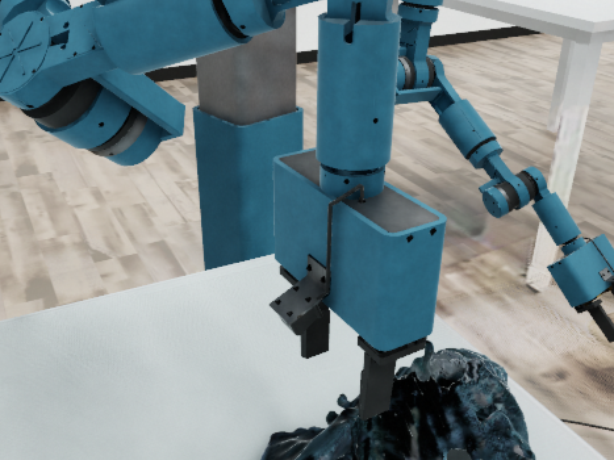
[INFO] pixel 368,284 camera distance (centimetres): 41.9
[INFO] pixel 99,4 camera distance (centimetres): 50.0
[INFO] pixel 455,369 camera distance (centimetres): 54.5
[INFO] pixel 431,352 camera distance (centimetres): 59.8
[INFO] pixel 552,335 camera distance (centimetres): 200.9
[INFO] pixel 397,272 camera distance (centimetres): 40.4
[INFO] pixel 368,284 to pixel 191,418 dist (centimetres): 28.7
